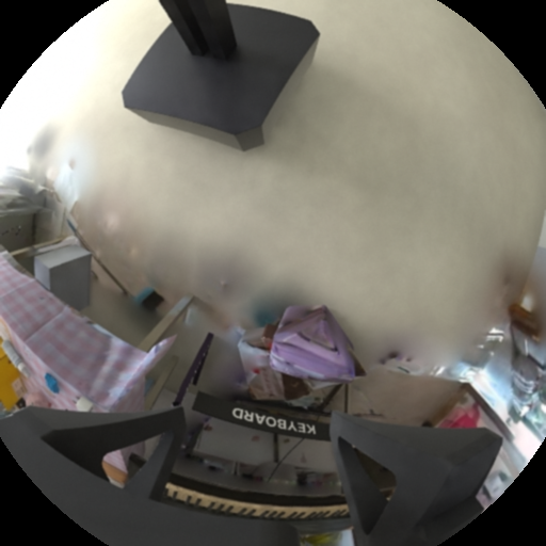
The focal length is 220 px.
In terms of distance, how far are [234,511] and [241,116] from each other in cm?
120.7

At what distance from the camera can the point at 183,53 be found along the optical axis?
459 millimetres

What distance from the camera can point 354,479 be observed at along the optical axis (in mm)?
54

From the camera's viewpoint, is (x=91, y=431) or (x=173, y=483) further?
(x=173, y=483)

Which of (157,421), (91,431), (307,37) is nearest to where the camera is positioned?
(91,431)

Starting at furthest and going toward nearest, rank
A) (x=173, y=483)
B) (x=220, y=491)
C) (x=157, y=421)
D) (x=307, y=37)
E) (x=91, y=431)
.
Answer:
(x=307, y=37) > (x=220, y=491) > (x=173, y=483) > (x=157, y=421) > (x=91, y=431)

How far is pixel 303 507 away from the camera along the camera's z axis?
38.2cm

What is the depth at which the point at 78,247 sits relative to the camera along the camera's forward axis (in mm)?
894

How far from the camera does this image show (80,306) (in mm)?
929

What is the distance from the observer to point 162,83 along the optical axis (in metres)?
0.497

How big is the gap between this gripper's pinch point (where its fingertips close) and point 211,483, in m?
0.608

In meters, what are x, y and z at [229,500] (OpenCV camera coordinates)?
(-0.118, 0.620, 0.357)

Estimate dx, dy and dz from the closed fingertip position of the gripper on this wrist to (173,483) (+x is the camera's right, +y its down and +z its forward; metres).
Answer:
(-0.256, 0.485, 0.257)

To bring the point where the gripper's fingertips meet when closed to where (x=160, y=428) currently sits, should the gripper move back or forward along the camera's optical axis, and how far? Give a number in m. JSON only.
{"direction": "back", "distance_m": 0.024}

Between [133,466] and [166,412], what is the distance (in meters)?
0.631

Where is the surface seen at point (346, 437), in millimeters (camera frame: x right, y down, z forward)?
(29, 64, 66)

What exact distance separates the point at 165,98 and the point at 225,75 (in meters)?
0.217

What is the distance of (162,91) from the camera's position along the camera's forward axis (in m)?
0.507

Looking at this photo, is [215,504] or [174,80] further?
[174,80]

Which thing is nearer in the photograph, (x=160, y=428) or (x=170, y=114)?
(x=160, y=428)

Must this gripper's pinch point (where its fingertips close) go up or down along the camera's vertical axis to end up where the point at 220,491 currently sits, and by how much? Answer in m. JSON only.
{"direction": "down", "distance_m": 0.519}

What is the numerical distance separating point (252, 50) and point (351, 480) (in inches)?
36.91

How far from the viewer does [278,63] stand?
1.599ft

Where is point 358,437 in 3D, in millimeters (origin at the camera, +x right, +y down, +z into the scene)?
(29, 56, 56)

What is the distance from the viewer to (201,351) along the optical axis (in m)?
0.924

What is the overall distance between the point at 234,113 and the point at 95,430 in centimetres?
74.3

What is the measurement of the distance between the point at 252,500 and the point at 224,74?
1293 mm
